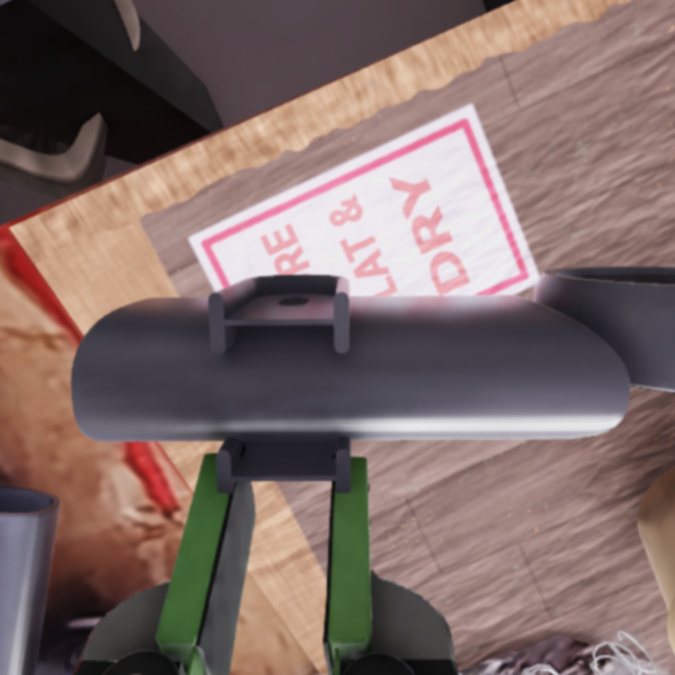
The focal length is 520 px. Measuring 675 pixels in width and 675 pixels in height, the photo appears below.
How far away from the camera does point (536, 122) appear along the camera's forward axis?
21.0 centimetres

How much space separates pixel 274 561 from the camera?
254 mm

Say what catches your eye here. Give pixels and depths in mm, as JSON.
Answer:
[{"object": "dark grey housing tube", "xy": [253, 348], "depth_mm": 99}]

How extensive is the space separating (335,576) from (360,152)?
0.565 feet

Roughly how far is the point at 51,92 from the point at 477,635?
0.501 meters

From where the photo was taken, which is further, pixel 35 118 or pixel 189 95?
pixel 189 95

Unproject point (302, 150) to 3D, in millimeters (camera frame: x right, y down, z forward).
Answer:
(-15, -78, 213)

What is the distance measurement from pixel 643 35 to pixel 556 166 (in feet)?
0.201

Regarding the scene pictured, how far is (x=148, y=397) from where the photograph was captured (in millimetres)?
98

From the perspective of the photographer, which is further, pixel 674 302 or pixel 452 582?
pixel 452 582

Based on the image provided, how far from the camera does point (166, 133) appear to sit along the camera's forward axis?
674mm

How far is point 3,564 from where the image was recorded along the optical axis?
22.0 cm

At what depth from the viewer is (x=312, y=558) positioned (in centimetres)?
25.4

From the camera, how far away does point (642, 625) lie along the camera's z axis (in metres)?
0.262

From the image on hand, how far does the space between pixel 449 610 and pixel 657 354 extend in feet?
0.684

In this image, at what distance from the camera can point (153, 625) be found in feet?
0.278

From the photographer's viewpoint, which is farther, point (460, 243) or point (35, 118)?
point (35, 118)

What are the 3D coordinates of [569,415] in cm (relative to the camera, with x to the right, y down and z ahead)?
(4.3, 1.4, 9.7)
